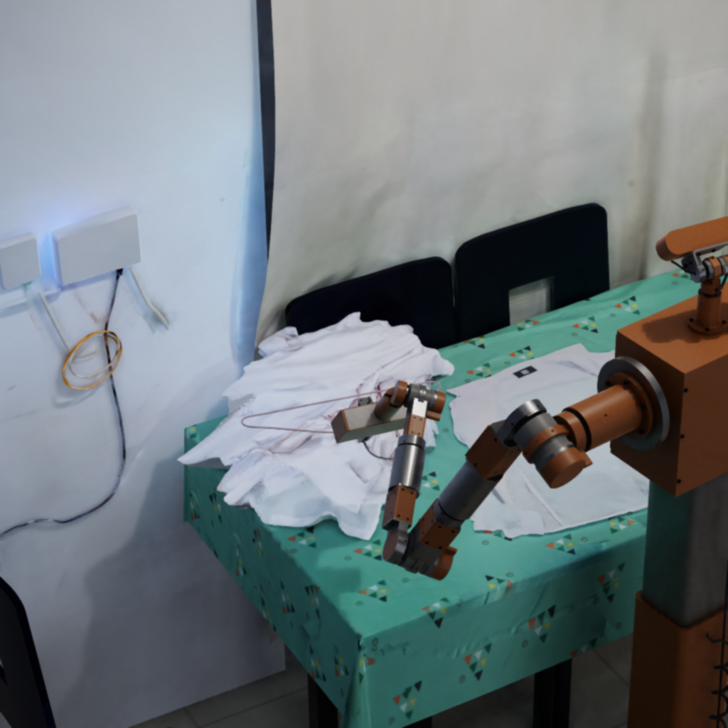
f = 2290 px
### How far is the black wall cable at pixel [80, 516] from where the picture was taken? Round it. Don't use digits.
four hundred ninety-four centimetres

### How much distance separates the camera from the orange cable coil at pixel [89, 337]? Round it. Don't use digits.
four hundred seventy-two centimetres

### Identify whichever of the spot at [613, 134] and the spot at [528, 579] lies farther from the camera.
the spot at [613, 134]

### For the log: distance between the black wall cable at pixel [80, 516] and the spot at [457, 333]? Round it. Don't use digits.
ninety-four centimetres

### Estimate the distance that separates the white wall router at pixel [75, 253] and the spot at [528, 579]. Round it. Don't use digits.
one hundred eleven centimetres

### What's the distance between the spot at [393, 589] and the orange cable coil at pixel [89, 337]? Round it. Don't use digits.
eighty-four centimetres

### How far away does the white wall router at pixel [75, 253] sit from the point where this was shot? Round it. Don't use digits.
four hundred fifty-eight centimetres

